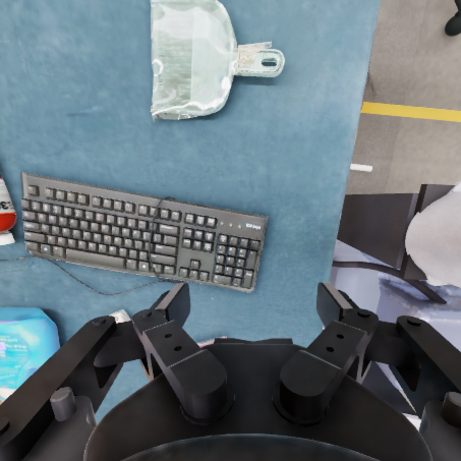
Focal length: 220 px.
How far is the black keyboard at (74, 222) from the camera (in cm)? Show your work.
Real span ≈ 22.9 cm
Opposite edges: (22, 213), (149, 236)
Apparent span = √((149 - 22)² + (236 - 213)²) = 129 px
Depth = focal length · real span / apparent span = 220 · 22.9 / 129 = 39.1 cm
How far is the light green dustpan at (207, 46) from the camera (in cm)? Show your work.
Real span ≈ 17.7 cm
Opposite edges: (151, 48), (271, 44)
Apparent span = √((271 - 151)² + (48 - 44)²) = 120 px
Depth = focal length · real span / apparent span = 220 · 17.7 / 120 = 32.5 cm
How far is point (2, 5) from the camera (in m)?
0.337
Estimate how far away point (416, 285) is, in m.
0.472
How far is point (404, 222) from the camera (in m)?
0.411
